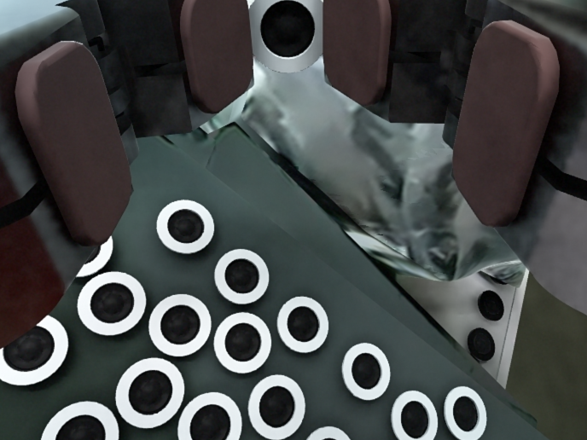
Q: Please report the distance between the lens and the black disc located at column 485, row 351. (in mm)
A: ~324 mm
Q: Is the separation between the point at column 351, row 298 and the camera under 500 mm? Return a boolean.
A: true
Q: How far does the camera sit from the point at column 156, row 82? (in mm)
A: ~102 mm
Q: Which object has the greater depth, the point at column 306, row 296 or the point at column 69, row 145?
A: the point at column 306, row 296
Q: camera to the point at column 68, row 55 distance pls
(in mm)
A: ~61 mm
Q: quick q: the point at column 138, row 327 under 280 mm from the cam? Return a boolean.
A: true
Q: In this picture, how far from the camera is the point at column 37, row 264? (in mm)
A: ~59 mm
